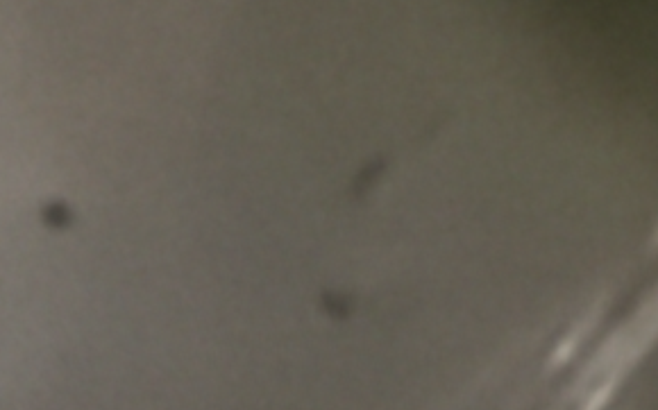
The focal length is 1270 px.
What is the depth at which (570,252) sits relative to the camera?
0.490ft

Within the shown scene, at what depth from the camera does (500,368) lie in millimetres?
149

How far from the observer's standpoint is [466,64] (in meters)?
0.14

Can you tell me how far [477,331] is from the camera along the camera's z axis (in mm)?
148

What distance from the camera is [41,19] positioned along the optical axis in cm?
13.1

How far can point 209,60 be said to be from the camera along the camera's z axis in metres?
0.14

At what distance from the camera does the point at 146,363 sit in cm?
13.8

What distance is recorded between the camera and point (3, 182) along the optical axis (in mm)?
132

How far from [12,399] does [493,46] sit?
0.215 feet

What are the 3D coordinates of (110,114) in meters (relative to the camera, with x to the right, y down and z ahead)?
(-0.023, -0.010, 0.134)

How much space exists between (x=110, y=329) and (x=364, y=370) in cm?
2.9

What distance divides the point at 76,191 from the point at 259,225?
2.0cm

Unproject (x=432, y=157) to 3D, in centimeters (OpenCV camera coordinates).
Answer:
(1.1, -0.5, 14.4)

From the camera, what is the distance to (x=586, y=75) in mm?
147

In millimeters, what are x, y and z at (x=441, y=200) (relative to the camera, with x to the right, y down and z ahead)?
(12, 0, 145)
